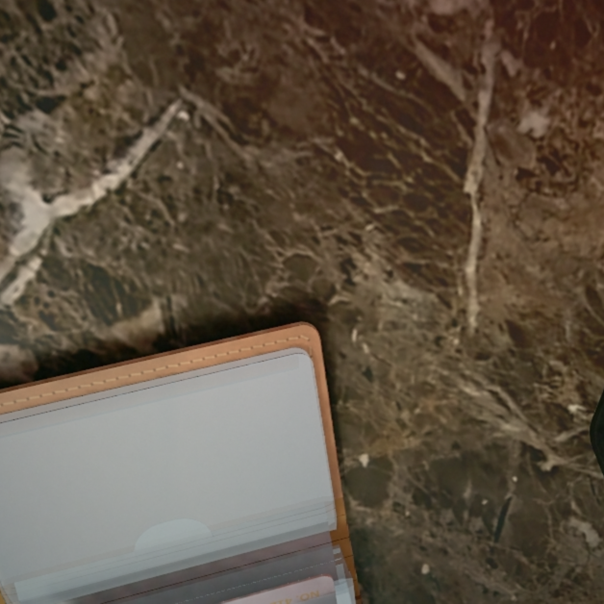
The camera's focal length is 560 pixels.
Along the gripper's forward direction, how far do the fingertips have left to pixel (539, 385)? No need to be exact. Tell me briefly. 8 cm or so.
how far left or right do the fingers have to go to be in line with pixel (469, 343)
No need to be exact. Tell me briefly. Around 6 cm to the right.
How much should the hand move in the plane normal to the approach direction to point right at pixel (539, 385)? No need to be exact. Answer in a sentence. The gripper should go 8 cm to the right and 6 cm down.
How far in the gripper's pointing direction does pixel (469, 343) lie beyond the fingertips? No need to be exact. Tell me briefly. Looks like 8 cm.
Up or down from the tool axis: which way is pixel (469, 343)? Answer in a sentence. For pointing at pixel (469, 343), the required vertical shift in the gripper's frame is down.
